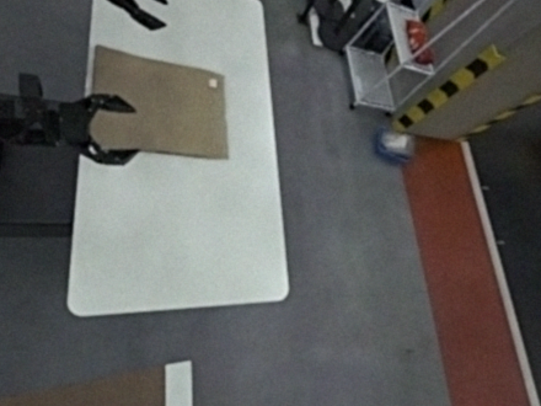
Of the rack at (363, 79) and the snack bag at (413, 30), nearest the camera position is the snack bag.
Measured point to point, the spot at pixel (355, 283) and the blue bin at (396, 151) are 1.11 meters apart.
Of the spot at pixel (126, 155) and the blue bin at (396, 151), nearest the camera position is the spot at pixel (126, 155).
Along the camera's viewing axis, the spot at pixel (41, 341) is 1.19 meters out.
The spot at pixel (39, 214) is at a depth of 1.10 meters.
